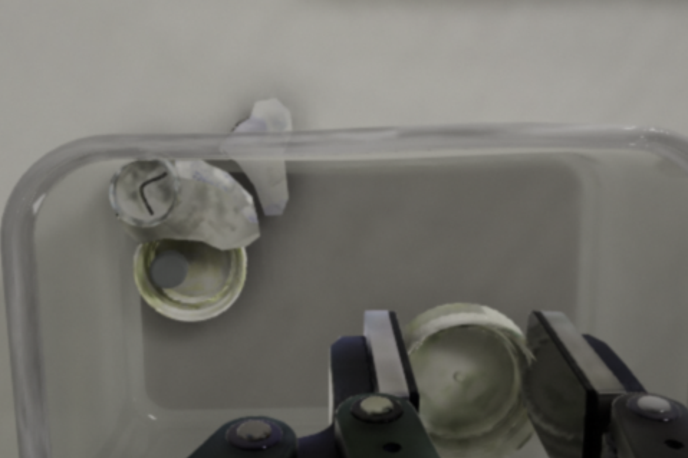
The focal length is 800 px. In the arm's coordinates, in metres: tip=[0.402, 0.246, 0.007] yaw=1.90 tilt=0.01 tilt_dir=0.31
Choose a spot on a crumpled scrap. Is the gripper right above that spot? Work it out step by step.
Crumpled scrap: pixel (224, 208)
Going straight down, the gripper lands at: (411, 240)
Gap right in the image ≈ -0.055 m
Gap up in the image ≈ 0.013 m
Image right, in the arm's axes = (cos(yaw), sin(yaw)) = (cos(1.90), sin(1.90)) = (-0.323, 0.946)
Image up, in the arm's axes = (-sin(yaw), cos(yaw)) = (-0.946, -0.323)
Move = gap right × image right + gap up × image up = -0.055 × (-0.323, 0.946) + 0.013 × (-0.946, -0.323) = (0.005, -0.056) m
Target = tip + move = (0.402, 0.246) + (0.005, -0.056) = (0.407, 0.190) m
Length of the move = √(0.005² + (-0.056)²) = 0.056 m
Lined up (within 0.02 m)? 0.056 ≥ 0.02, so no
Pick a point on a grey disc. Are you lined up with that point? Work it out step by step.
Grey disc: pixel (173, 267)
Going straight down, the gripper lands at: (411, 240)
Gap right in the image ≈ -0.069 m
Gap up in the image ≈ -0.004 m
Image right, in the arm's axes = (cos(yaw), sin(yaw)) = (cos(1.90), sin(1.90)) = (-0.323, 0.946)
Image up, in the arm's axes = (-sin(yaw), cos(yaw)) = (-0.946, -0.323)
Move = gap right × image right + gap up × image up = -0.069 × (-0.323, 0.946) + (-0.004) × (-0.946, -0.323) = (0.026, -0.064) m
Target = tip + move = (0.402, 0.246) + (0.026, -0.064) = (0.428, 0.182) m
Length of the move = √(0.026² + (-0.064)²) = 0.069 m
Lined up (within 0.02 m)? 0.069 ≥ 0.02, so no
